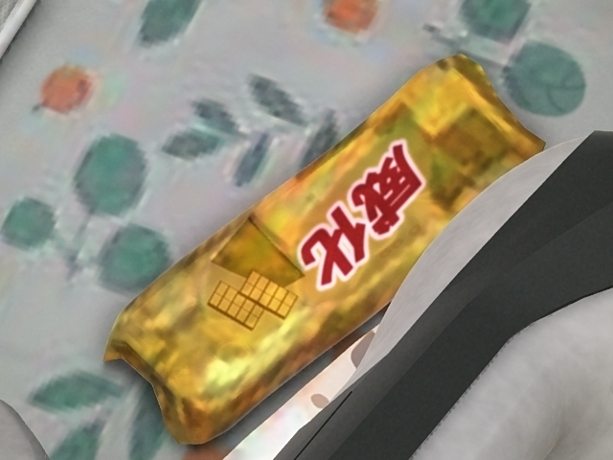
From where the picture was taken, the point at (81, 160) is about 889 mm away.
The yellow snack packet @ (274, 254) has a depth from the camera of 845 mm.
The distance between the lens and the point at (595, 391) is 396 mm.
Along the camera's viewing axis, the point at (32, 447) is 581 mm out.
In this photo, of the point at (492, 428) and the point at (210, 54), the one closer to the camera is the point at (492, 428).
